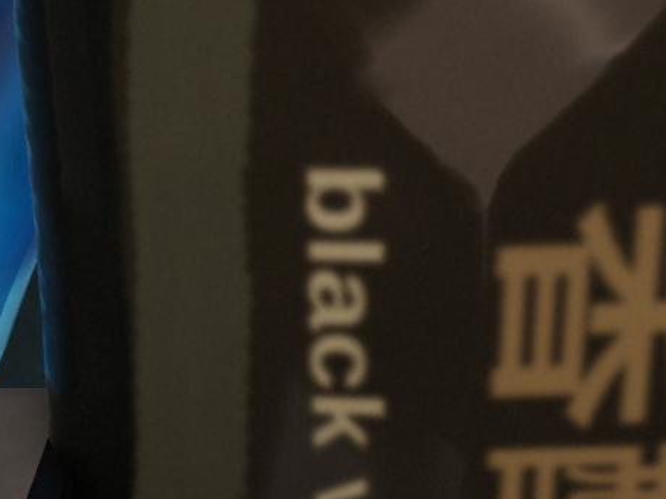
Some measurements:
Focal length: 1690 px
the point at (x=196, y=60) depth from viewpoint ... 7.2 cm.
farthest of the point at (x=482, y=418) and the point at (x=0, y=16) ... The point at (x=0, y=16).
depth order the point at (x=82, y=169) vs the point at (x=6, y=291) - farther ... The point at (x=6, y=291).
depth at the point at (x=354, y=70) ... 7.0 cm.
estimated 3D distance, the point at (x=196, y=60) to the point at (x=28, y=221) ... 4.8 cm.
